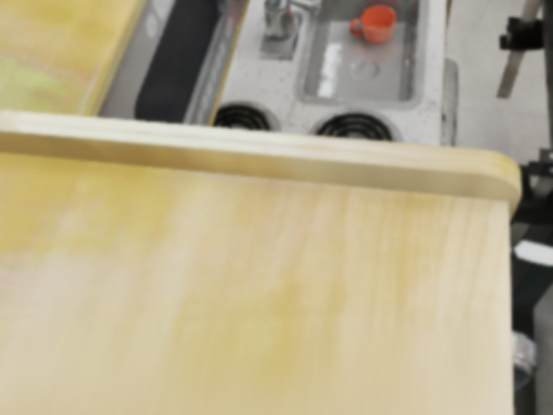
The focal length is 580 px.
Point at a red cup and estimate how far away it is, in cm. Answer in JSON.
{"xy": [380, 18], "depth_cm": 98.0}
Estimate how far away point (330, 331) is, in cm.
22.9
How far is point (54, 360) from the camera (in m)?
0.235
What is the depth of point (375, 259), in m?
0.242
